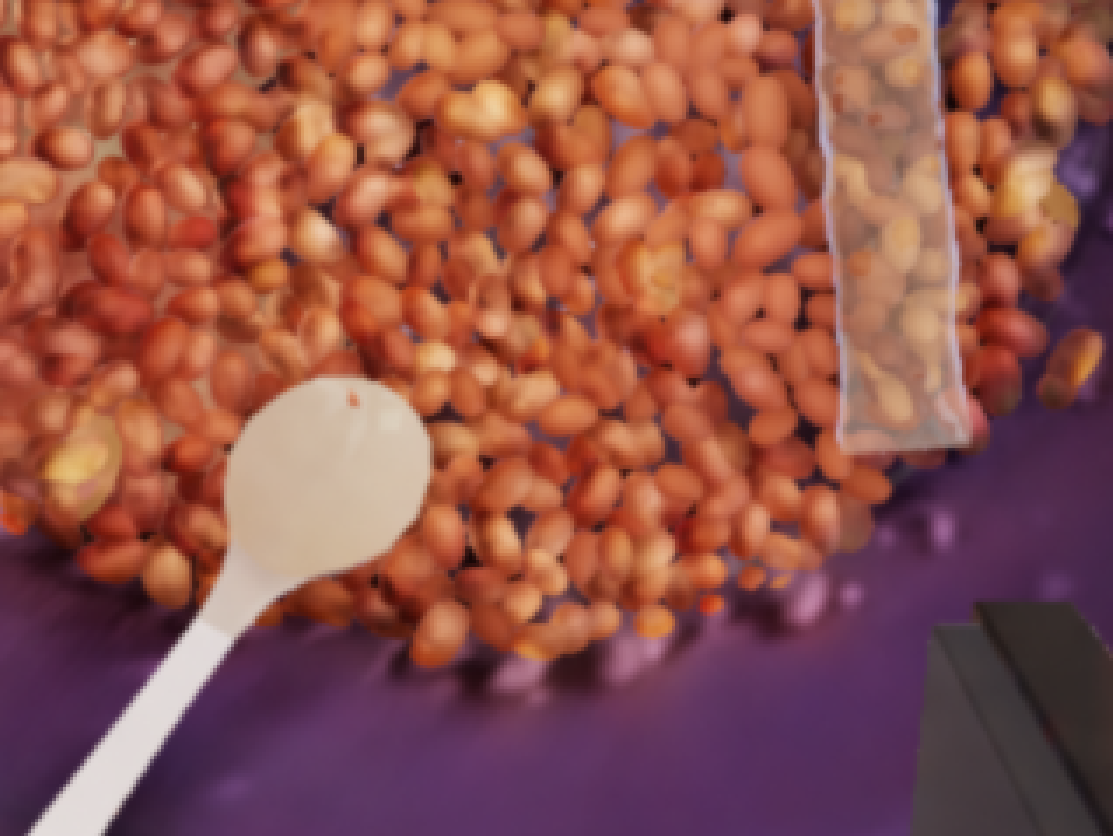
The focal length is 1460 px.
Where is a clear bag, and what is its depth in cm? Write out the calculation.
Position in the image: (897, 222)
Edges: (815, 79), (937, 71)
Size in pixels = √((937 - 815)² + (79 - 71)²) = 122 px
Actual size ≈ 2.1 cm
Depth = focal length · actual size / size in pixels = 1460 · 2.1 / 122 = 25.1 cm
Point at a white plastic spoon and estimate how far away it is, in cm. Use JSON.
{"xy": [351, 487], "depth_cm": 25.4}
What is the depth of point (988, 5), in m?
0.28
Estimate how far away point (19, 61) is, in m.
0.25
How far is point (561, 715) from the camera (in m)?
0.25
